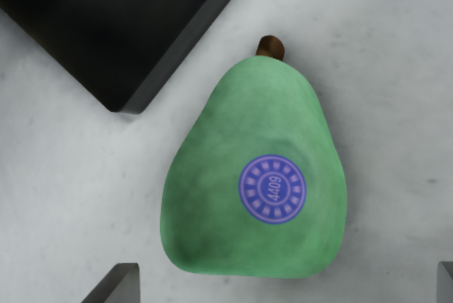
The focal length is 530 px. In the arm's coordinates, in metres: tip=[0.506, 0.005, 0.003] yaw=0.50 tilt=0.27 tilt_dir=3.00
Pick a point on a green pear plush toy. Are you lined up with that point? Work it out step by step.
Green pear plush toy: at (256, 118)
Where the gripper would land: (294, 273)
Error right in the picture ≈ -0.011 m
Error up in the picture ≈ 0.049 m
Picture right, in the arm's axes = (cos(yaw), sin(yaw)) = (cos(0.50), sin(0.50)) = (0.878, 0.479)
Picture up, in the arm's axes = (-sin(yaw), cos(yaw)) = (-0.479, 0.878)
Move = error right · picture right + error up · picture up = -0.011 · (0.878, 0.479) + 0.049 · (-0.479, 0.878) = (-0.033, 0.038) m
Goal = tip + move = (0.506, 0.005) + (-0.033, 0.038) = (0.473, 0.043) m
Length of the move = √((-0.033)² + 0.038²) = 0.050 m
Lined up (within 0.02 m)? 0.050 ≥ 0.02, so no
